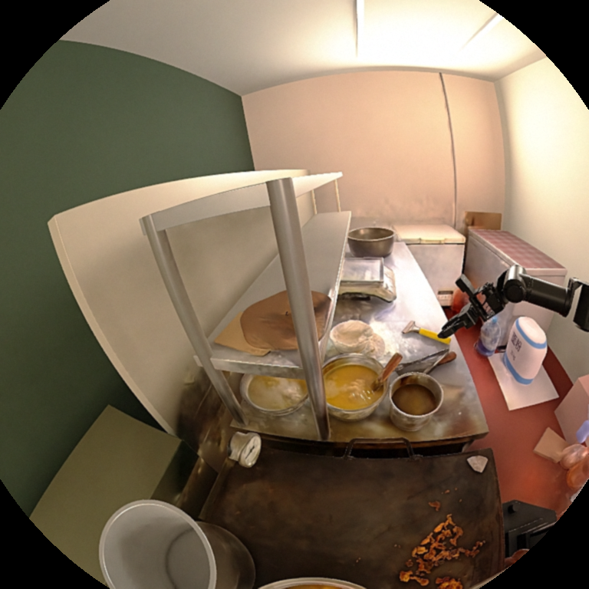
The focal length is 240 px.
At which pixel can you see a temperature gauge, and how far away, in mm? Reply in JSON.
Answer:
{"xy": [245, 446], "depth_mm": 457}

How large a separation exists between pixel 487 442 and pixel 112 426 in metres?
2.042

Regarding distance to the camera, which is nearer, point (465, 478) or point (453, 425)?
point (465, 478)

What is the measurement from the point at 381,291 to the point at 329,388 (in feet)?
2.025

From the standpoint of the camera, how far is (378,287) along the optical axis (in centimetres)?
111.8

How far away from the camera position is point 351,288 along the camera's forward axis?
1171 millimetres

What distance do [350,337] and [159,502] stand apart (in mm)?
826

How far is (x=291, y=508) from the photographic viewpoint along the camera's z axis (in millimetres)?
402

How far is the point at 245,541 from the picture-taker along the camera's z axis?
0.324 m

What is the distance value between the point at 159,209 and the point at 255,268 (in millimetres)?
639

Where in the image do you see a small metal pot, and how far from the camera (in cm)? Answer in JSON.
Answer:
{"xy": [419, 397], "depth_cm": 58.0}

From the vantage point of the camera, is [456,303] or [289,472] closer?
[289,472]

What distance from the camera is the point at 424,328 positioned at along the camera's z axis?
919mm

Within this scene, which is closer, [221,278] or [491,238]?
[221,278]

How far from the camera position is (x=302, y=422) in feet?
2.143

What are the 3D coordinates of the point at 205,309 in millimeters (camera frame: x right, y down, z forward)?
(-304, 51, 783)

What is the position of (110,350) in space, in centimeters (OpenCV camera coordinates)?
(-41.7, 12.6, 42.2)

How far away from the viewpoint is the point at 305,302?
37.5 cm

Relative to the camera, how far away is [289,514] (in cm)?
38.7
